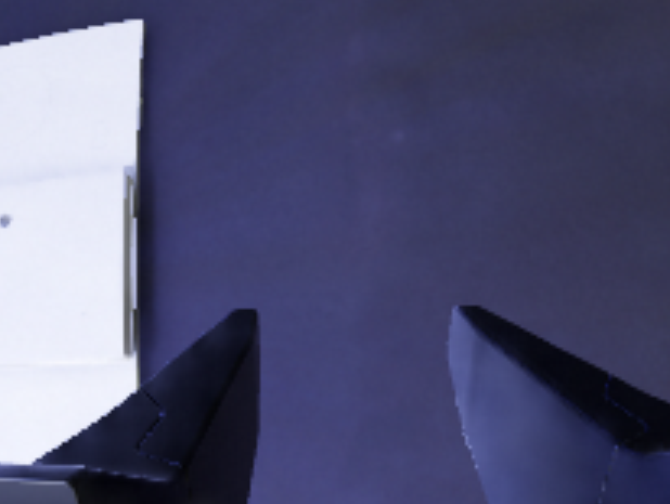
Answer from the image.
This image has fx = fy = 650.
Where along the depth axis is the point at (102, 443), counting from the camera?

59 mm

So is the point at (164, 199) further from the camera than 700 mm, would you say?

no

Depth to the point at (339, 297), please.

345 mm

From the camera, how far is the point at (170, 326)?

343 mm

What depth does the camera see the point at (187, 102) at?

378 mm

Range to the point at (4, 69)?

383 mm

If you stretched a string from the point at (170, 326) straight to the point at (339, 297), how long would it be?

93 mm

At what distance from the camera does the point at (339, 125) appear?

371 mm

